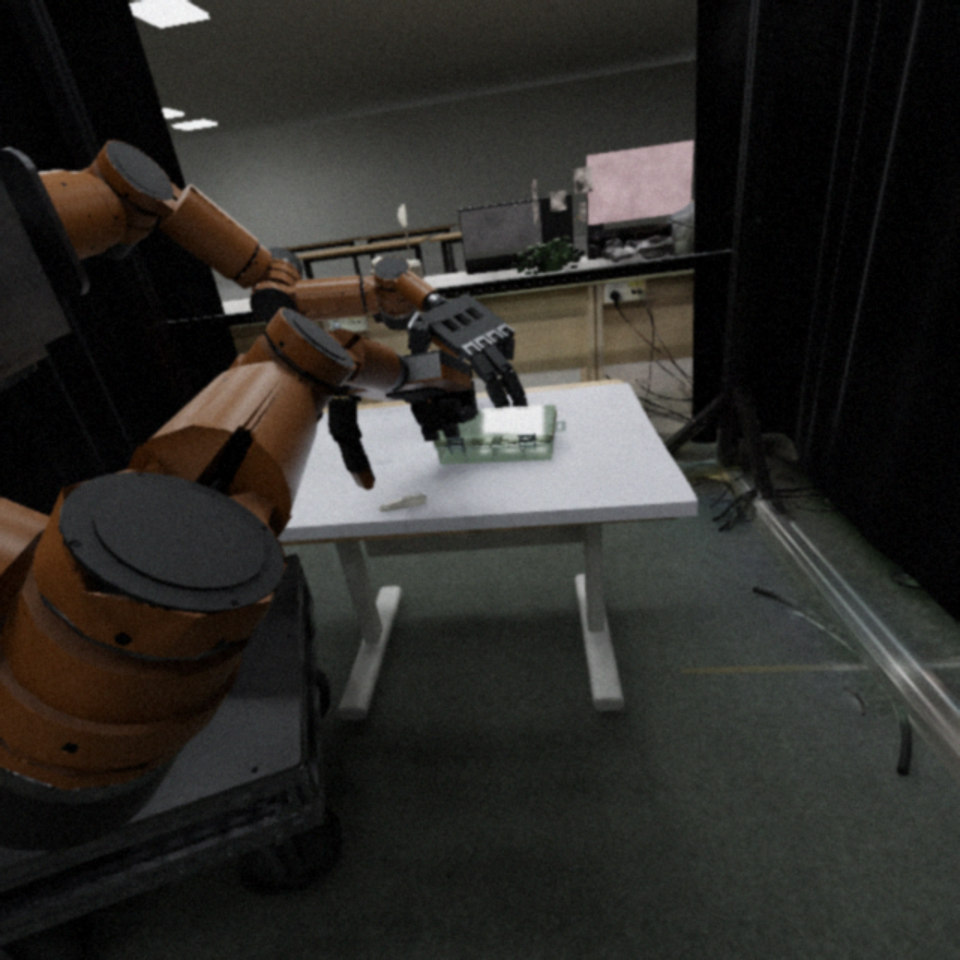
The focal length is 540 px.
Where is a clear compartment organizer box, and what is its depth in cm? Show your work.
Pixel: (498, 431)
Opposite edges: (439, 438), (563, 431)
Apparent span = sqrt((563 - 439)**2 + (438 - 431)**2) = 124 px
True span ~ 20.4 cm
Depth = focal length * true span / apparent span = 540 * 20.4 / 124 = 88.8 cm
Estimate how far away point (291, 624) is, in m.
0.969
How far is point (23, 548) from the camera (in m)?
0.227
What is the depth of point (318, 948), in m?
0.873
